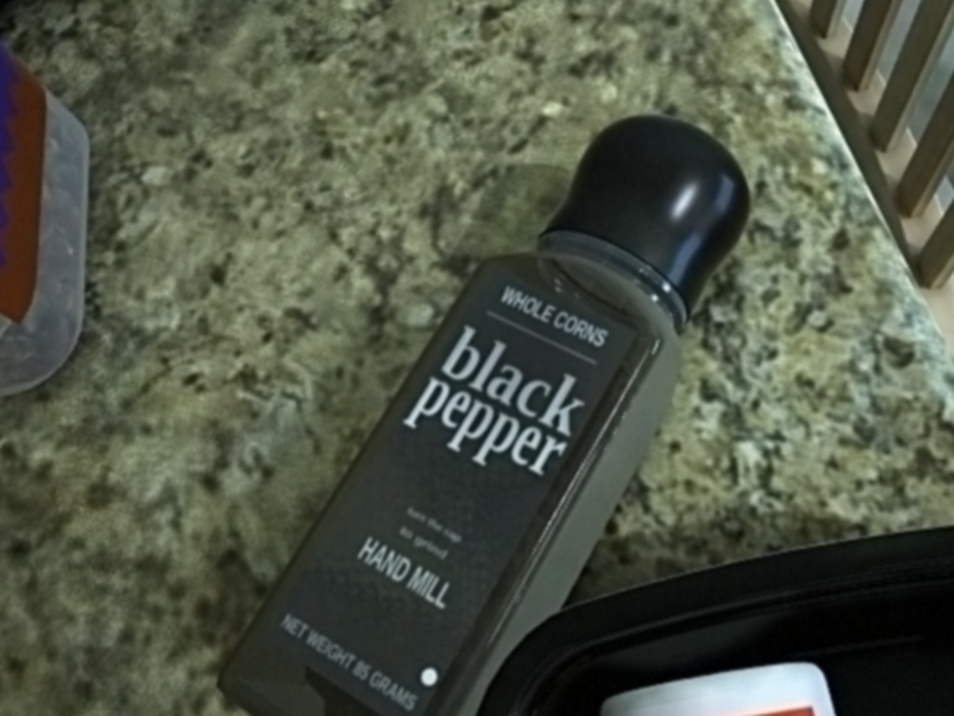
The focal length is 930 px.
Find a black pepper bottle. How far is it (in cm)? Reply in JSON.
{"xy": [439, 558], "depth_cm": 20.2}
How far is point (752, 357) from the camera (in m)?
0.264
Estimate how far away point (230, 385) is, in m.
0.288
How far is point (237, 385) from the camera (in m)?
0.287
